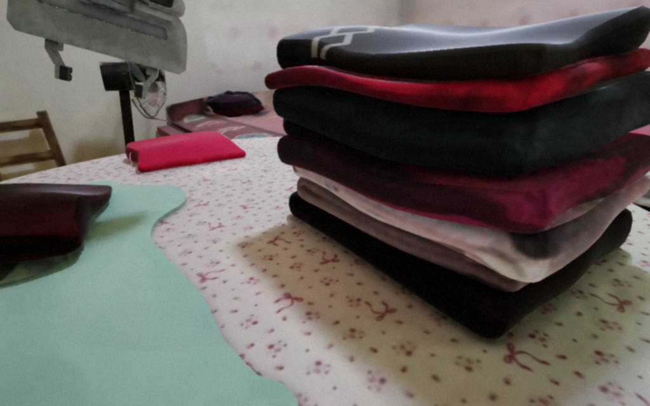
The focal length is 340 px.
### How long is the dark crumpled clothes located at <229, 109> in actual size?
It measures roughly 0.329 meters.

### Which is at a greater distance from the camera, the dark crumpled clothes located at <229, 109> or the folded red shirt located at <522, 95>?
Looks like the dark crumpled clothes.

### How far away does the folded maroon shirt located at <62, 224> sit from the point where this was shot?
The camera is 0.392 meters from the folded maroon shirt located at <62, 224>.

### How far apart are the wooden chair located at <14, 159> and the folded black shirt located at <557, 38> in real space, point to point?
I get 2.117 meters.

